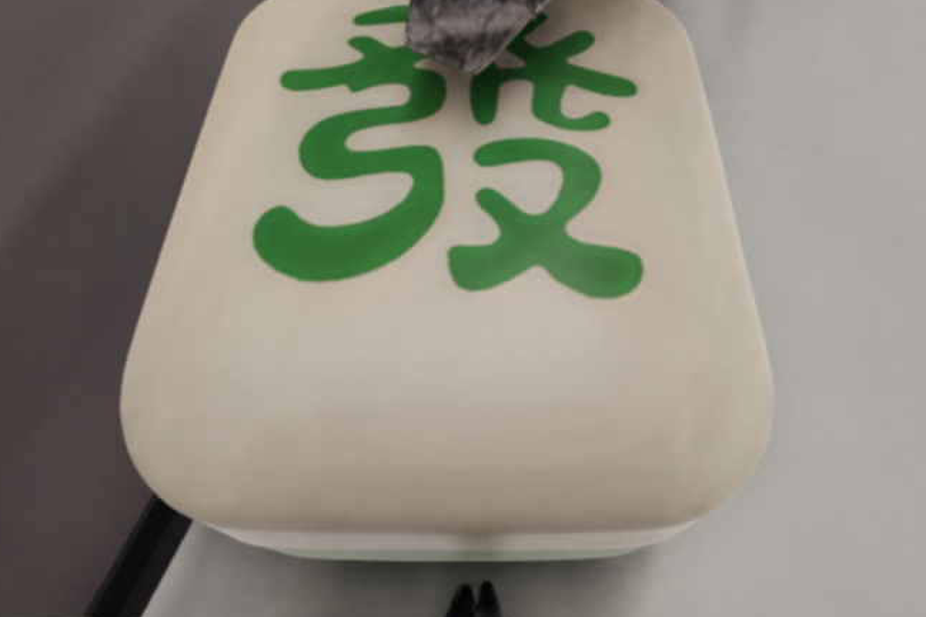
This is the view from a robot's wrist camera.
(1) Where is the surface at (788, 383) left-right relative to the gripper fingers, and how far? Give it in centimetres. Round it. Format: JSON Count left as positive.
Solution: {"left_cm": -7}
(2) Forward distance along the approach axis, fingertips to the surface at (788, 383)? Give it in centimetres. Round it. Format: JSON
Solution: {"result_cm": 5}
